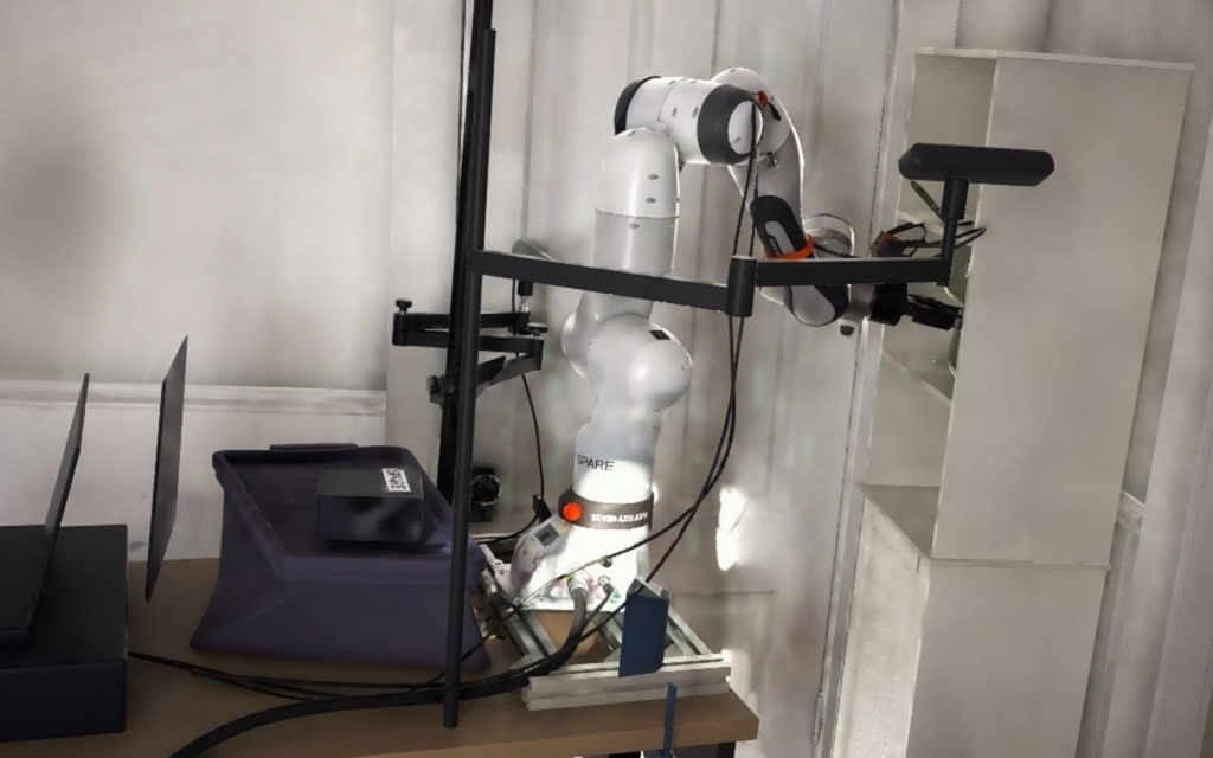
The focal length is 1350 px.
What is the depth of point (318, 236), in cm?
241.1
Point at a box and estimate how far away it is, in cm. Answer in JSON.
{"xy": [371, 489], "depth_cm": 167.0}
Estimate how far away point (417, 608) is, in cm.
164.8
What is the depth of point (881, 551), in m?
2.359
